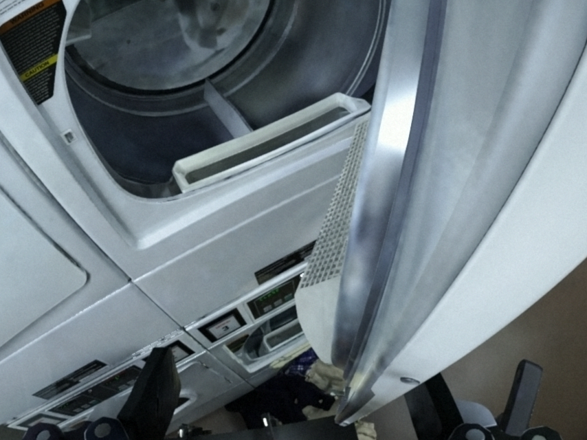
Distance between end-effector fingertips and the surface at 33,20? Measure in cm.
about 38.0cm

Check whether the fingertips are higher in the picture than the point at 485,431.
yes

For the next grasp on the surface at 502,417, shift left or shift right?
right

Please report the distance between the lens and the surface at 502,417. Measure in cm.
about 39.2cm

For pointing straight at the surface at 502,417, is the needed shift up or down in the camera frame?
down

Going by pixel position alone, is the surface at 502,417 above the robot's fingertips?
no

